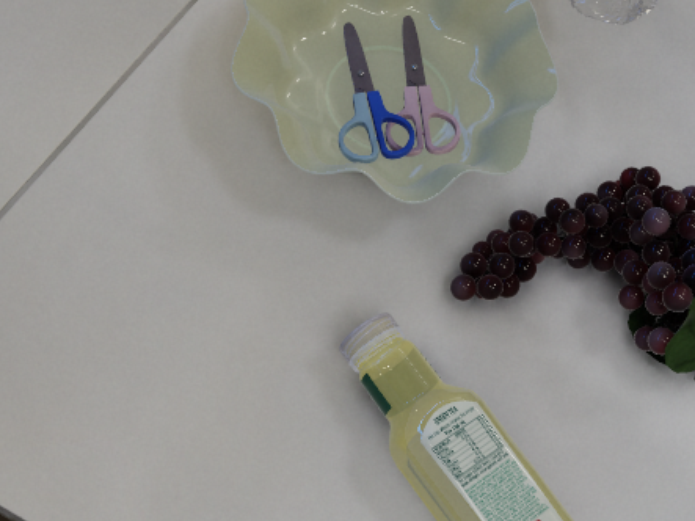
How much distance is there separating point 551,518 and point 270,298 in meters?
0.234

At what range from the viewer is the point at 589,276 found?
737mm

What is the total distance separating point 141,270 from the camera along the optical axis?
0.708 metres

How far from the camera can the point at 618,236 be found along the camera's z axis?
2.328ft

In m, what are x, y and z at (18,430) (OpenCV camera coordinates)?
(-0.194, 0.102, 0.656)

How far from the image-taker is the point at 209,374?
2.235 ft

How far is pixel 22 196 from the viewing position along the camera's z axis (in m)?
0.722

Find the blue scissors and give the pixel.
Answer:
(356, 74)

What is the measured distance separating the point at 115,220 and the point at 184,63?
132mm

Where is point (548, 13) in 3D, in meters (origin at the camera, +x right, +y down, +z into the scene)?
(0.159, -0.194, 0.834)

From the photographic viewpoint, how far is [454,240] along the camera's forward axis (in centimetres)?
73.9

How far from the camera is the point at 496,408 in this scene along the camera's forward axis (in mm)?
688

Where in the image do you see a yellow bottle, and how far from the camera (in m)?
(465,466), 0.608 m

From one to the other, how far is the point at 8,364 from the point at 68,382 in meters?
0.037

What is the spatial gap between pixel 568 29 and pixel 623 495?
1.217 ft

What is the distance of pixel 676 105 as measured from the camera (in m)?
0.809
